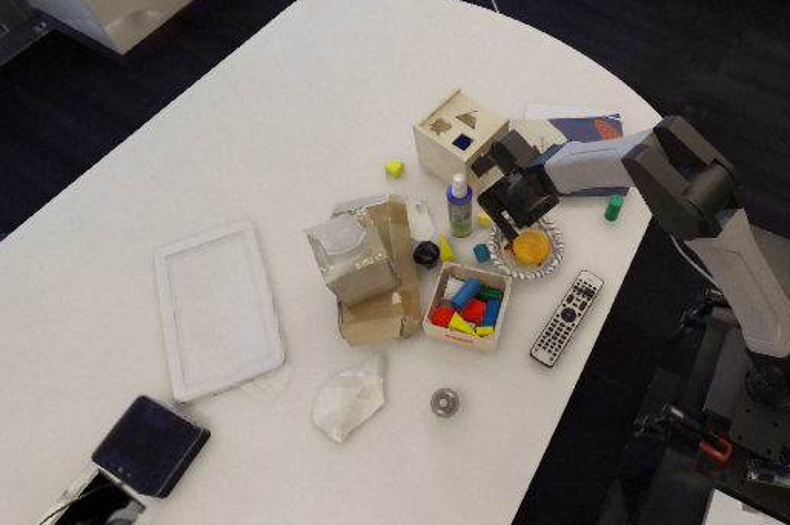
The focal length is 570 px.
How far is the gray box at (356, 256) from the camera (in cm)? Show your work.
True size ≈ 11.4 cm
Endpoints: (321, 272), (384, 244)
Apparent size = sqrt((384 - 321)^2 + (272 - 244)^2) = 69 px
Depth = focal length * true size / apparent size = 570 * 11.4 / 69 = 94.2 cm
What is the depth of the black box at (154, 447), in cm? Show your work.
True size ≈ 13.6 cm
Endpoints: (117, 421), (185, 470)
Apparent size = sqrt((185 - 117)^2 + (470 - 421)^2) = 84 px
Depth = focal length * true size / apparent size = 570 * 13.6 / 84 = 92.3 cm
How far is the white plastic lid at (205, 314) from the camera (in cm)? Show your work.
True size ≈ 20.7 cm
Endpoints: (162, 325), (273, 298)
Apparent size = sqrt((273 - 162)^2 + (325 - 298)^2) = 114 px
Depth = focal length * true size / apparent size = 570 * 20.7 / 114 = 103.5 cm
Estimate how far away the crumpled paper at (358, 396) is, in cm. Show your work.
True size ≈ 9.4 cm
Endpoints: (338, 375), (372, 412)
Apparent size = sqrt((372 - 338)^2 + (412 - 375)^2) = 50 px
Depth = focal length * true size / apparent size = 570 * 9.4 / 50 = 107.2 cm
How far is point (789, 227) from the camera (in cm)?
203.3
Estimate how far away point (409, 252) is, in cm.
112.5
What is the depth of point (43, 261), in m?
1.164
